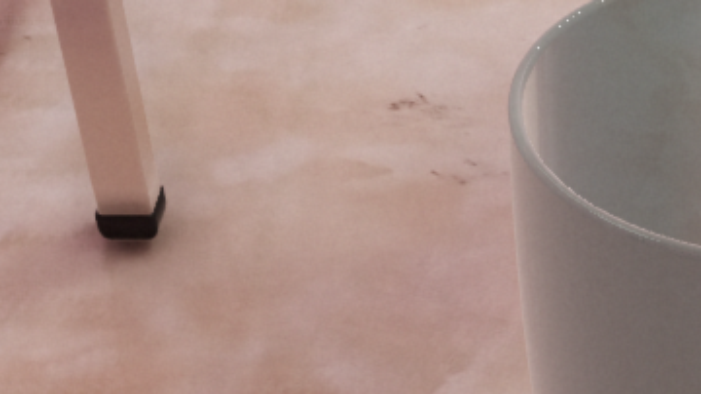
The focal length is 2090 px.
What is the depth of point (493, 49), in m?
0.536
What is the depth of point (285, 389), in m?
0.436
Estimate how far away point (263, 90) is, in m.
0.525
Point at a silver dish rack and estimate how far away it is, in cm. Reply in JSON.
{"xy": [117, 184], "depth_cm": 46.6}
